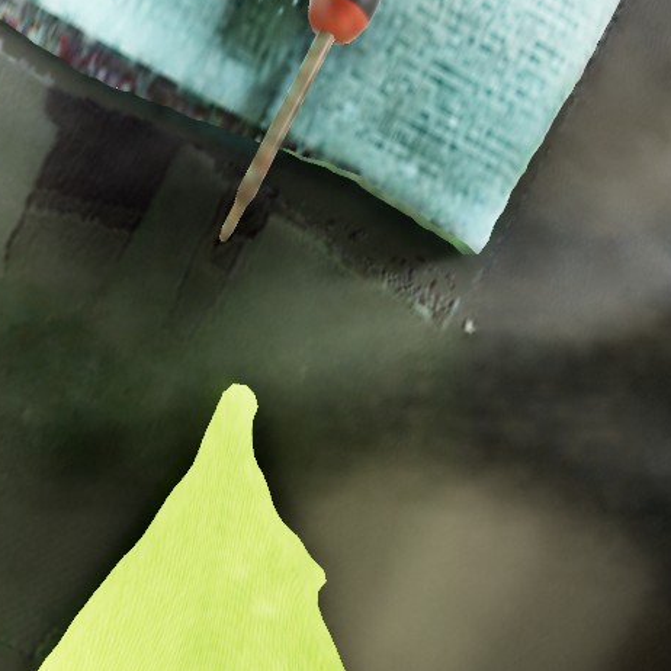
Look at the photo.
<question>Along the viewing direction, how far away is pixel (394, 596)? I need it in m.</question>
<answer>About 0.150m</answer>
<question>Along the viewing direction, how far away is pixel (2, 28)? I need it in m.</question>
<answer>About 0.135m</answer>
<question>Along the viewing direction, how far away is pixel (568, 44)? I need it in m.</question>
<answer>About 0.149m</answer>
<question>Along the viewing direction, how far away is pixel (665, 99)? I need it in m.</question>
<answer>About 0.162m</answer>
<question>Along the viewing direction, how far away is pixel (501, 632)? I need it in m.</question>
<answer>About 0.155m</answer>
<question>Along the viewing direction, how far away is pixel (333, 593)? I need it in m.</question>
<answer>About 0.148m</answer>
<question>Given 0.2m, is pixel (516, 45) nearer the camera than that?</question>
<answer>Yep</answer>
